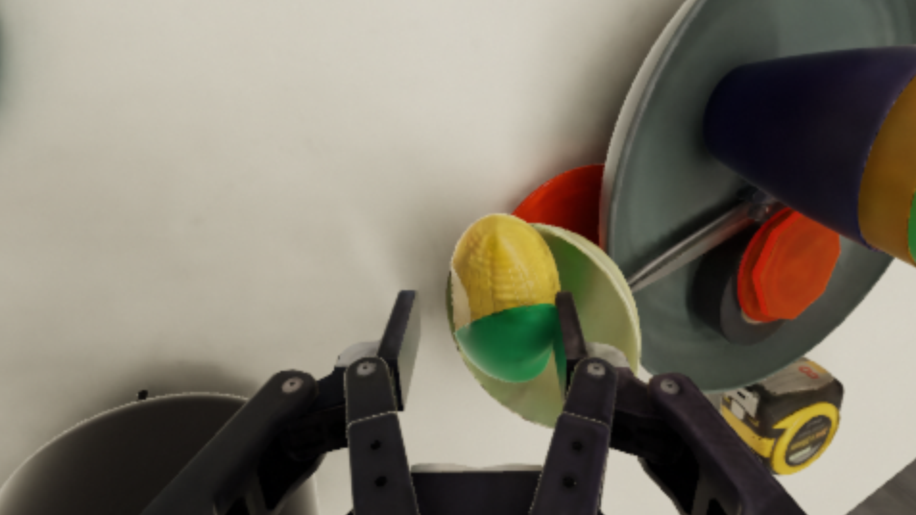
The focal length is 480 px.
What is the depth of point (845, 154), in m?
0.16
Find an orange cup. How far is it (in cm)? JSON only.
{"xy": [888, 227], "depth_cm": 15.9}
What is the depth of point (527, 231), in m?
0.16
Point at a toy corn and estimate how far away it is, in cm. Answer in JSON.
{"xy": [513, 285], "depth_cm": 15.8}
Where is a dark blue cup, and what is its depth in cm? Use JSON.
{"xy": [788, 104], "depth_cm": 18.6}
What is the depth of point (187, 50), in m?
0.16
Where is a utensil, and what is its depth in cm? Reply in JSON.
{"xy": [738, 221], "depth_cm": 25.4}
